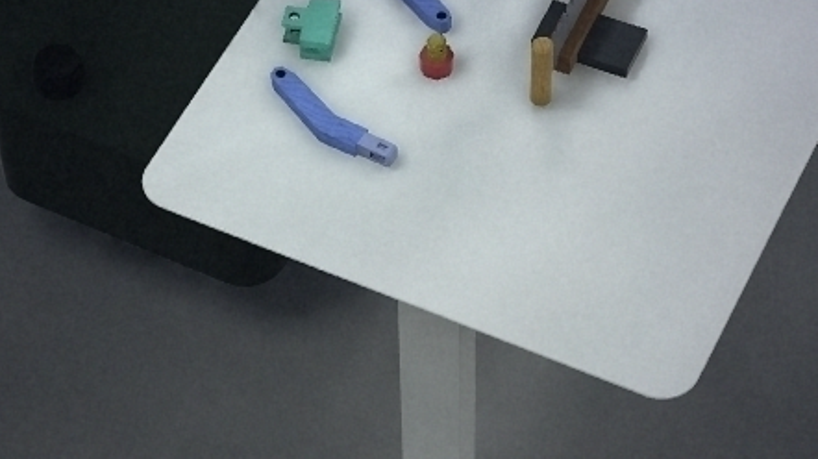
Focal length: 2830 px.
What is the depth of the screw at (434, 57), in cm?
290.6
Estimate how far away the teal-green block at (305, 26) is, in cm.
292.8
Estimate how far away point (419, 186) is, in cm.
284.8
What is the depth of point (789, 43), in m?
2.94
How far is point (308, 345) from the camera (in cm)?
368.1
